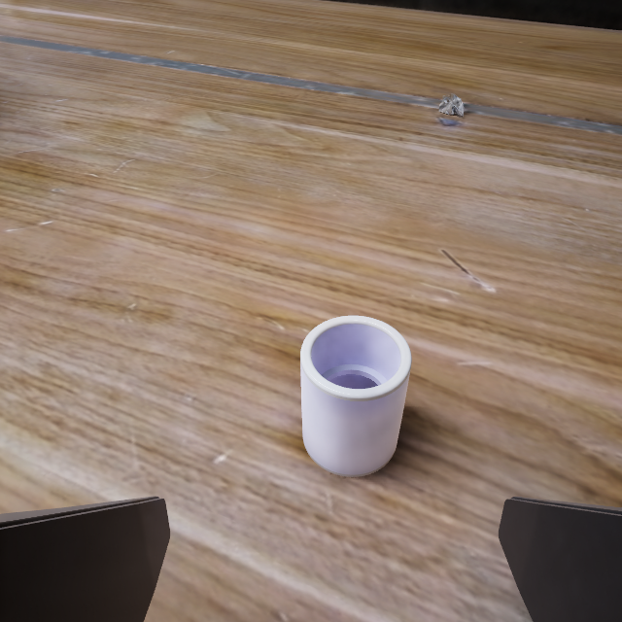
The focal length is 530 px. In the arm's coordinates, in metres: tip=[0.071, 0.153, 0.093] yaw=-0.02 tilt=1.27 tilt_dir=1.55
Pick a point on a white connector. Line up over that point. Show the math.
White connector: at (358, 360)
Going straight down, the gripper lands at: (330, 595)
Offset right in the image ~ 0.012 m
Offset up in the image ~ 0.066 m
Image right, in the arm's axes = (cos(yaw), sin(yaw)) = (cos(-0.02), sin(-0.02)) = (1.000, -0.020)
Image up, in the arm's axes = (-sin(yaw), cos(yaw)) = (0.020, 1.000)
Move = offset right * image right + offset up * image up = 0.012 * (1.000, -0.020) + 0.066 * (0.020, 1.000) = (0.013, 0.066) m
Goal = tip + move = (0.071, 0.153) + (0.013, 0.066) = (0.084, 0.219) m
Length of the move = sqrt(0.013**2 + 0.066**2) = 0.067 m
Lined up before the move (within 0.02 m)? 0.067 >= 0.02, so no
